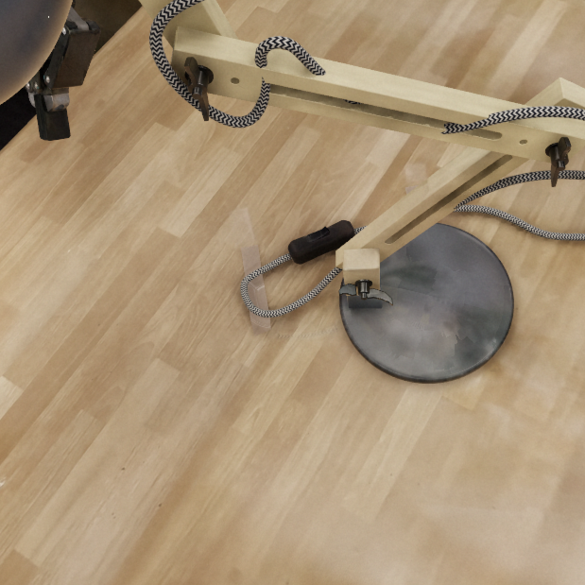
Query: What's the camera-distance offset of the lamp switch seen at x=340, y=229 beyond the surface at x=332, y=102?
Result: 27.1 centimeters
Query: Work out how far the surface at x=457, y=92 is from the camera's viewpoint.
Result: 36.8 centimeters
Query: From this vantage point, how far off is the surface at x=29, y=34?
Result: 30.6 centimeters
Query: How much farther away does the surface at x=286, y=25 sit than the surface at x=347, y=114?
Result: 40.1 centimeters
